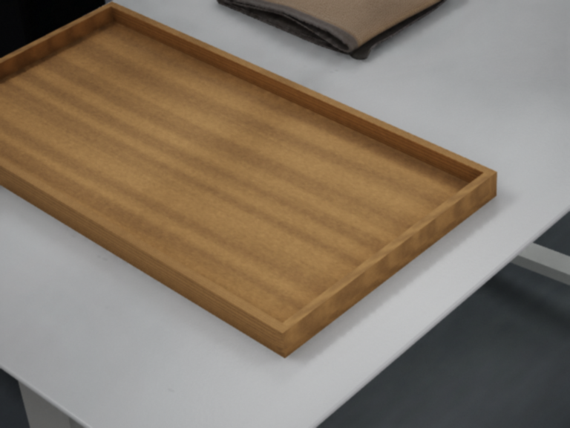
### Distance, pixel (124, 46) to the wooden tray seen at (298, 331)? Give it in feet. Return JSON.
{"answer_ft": 1.6}

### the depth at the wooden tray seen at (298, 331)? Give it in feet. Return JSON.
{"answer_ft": 3.3}

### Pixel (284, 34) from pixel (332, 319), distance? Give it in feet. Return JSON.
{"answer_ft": 1.5}

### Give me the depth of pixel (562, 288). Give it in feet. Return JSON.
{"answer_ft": 7.4}

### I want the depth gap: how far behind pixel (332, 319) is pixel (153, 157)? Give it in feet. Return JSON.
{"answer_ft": 0.6}

